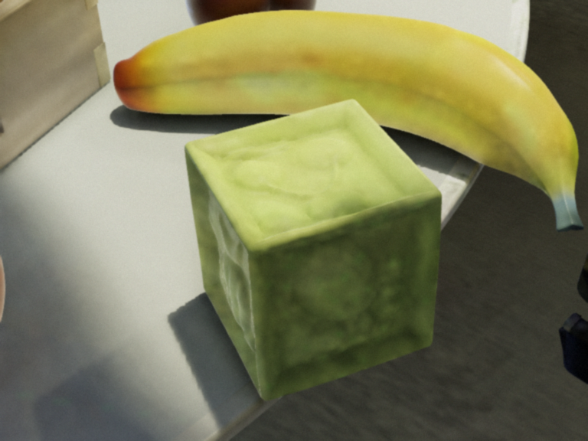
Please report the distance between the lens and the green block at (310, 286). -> 28.5 centimetres
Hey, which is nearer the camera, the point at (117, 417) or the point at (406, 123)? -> The point at (117, 417)
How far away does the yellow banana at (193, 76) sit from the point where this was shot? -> 40.3 centimetres
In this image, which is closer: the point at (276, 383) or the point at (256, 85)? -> The point at (276, 383)
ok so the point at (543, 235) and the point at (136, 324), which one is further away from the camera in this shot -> The point at (543, 235)
